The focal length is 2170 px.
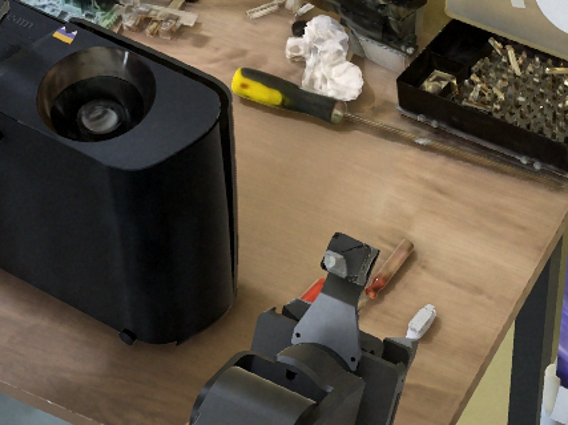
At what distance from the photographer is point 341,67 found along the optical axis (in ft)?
6.11

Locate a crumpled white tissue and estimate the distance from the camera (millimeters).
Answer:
[330, 68], 1861 millimeters

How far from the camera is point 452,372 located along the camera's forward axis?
168.3 centimetres

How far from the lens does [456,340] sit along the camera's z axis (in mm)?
1702

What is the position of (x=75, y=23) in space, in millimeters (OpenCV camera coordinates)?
(-156, -142, 1624)

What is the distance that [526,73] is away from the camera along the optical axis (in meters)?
1.84

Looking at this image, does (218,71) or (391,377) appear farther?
(218,71)

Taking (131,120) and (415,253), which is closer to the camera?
(131,120)

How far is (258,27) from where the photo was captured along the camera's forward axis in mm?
1932

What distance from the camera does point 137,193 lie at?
61.14 inches

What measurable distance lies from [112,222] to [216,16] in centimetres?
40.1

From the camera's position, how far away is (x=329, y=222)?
1.78 meters

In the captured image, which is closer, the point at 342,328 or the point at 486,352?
the point at 342,328

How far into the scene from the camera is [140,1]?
1959 mm

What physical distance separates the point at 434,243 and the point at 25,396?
1.155ft

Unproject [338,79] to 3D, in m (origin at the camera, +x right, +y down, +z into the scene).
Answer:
(0.047, -0.114, 1.857)

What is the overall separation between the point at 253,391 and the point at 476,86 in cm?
58.0

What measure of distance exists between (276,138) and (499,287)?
0.801 feet
